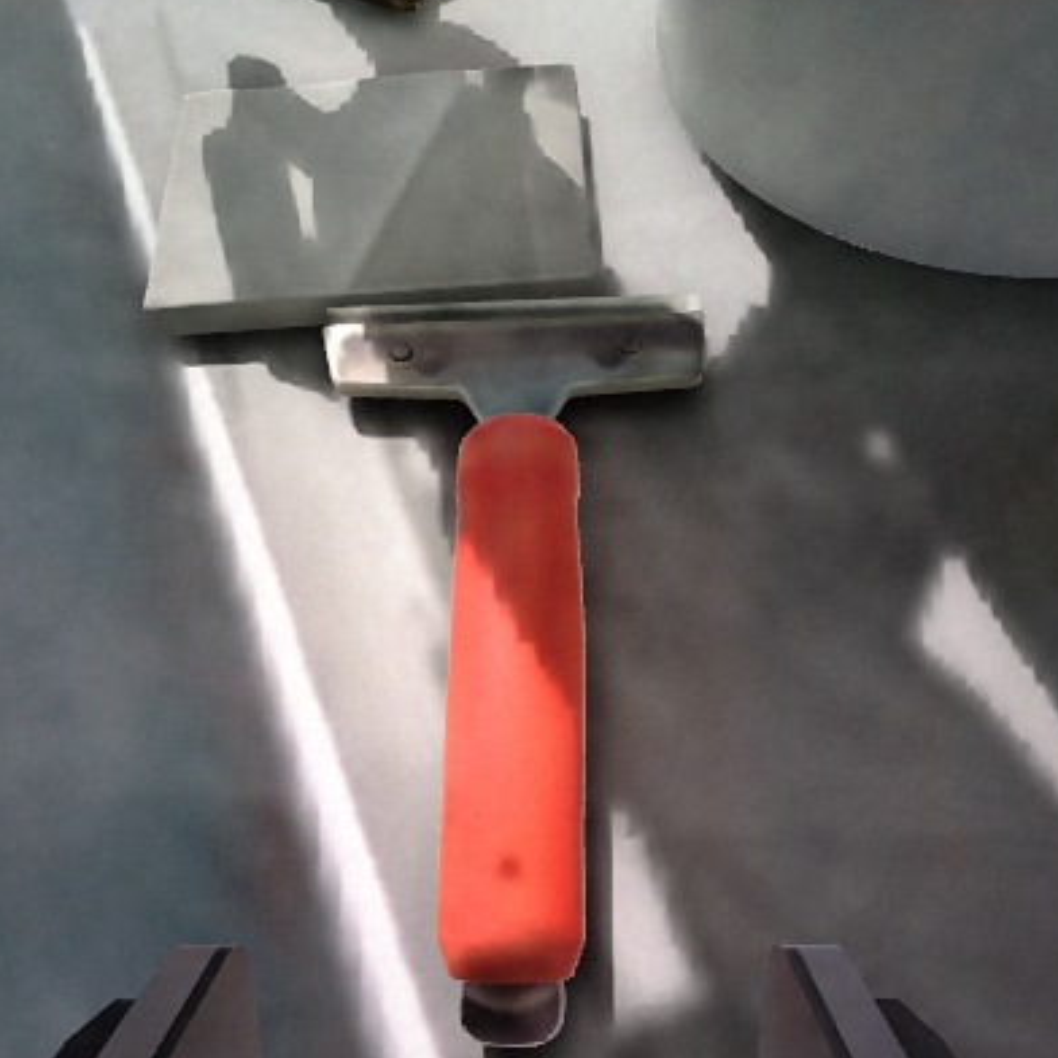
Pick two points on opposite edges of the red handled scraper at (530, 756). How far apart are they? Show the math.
Real size: about 17.5 cm
Edges: (512, 300), (542, 1044)
Size in the image = sqrt((542 - 512)^2 + (1044 - 300)^2) = 745 px
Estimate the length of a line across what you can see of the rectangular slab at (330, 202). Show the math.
Real size: about 12.7 cm
Edges: (159, 217), (585, 180)
Size in the image = sqrt((585 - 159)^2 + (217 - 180)^2) = 428 px
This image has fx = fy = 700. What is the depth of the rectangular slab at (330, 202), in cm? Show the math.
Distance = focal length * real size / size in the image = 700 * 12.7 / 428 = 20.8 cm
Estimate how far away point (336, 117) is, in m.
0.22
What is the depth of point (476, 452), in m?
0.17
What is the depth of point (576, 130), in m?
0.21
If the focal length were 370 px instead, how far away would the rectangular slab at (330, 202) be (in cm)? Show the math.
Distance = focal length * real size / size in the image = 370 * 12.7 / 428 = 11.0 cm
